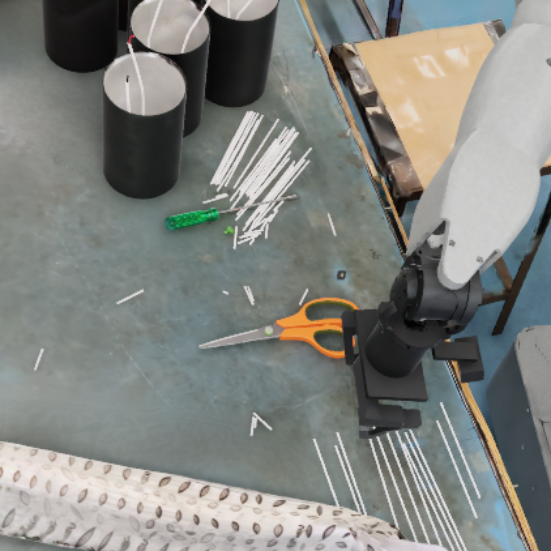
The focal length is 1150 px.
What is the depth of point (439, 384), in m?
1.373
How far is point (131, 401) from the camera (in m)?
1.300
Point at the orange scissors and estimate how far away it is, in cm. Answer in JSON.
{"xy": [295, 329], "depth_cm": 136.5}
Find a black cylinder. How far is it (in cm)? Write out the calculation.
Position in the image: (136, 102)
Opposite edges: (144, 52), (144, 199)
Apparent size = 199 - 52 = 147 px
Actual size ~ 18.0 cm
Depth = focal length * actual size / apparent size = 1150 * 18.0 / 147 = 140.8 cm
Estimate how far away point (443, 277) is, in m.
1.039
